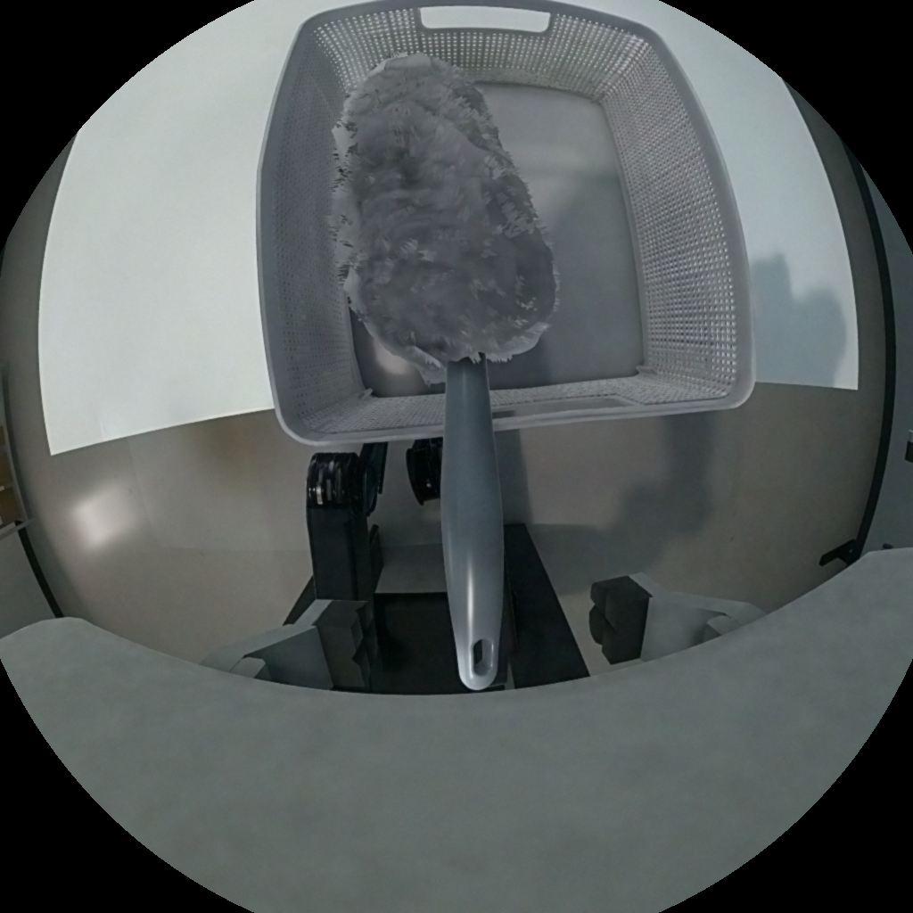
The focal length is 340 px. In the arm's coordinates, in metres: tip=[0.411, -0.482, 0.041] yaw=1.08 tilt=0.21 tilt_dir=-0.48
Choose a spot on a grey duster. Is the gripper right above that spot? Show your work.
Grey duster: at (468, 216)
Spot straight below the gripper: (472, 535)
Error right in the image ≈ 0.007 m
Error up in the image ≈ 0.124 m
Image right, in the arm's axes = (cos(yaw), sin(yaw)) = (cos(1.08), sin(1.08)) = (0.471, 0.882)
Image up, in the arm's axes = (-sin(yaw), cos(yaw)) = (-0.882, 0.471)
Move = error right × image right + error up × image up = 0.007 × (0.471, 0.882) + 0.124 × (-0.882, 0.471) = (-0.106, 0.065) m
New position = tip + move = (0.411, -0.482) + (-0.106, 0.065) = (0.305, -0.417) m
Length of the move = √((-0.106)² + 0.065²) = 0.124 m
Lined up (within 0.02 m)? 0.124 ≥ 0.02, so no
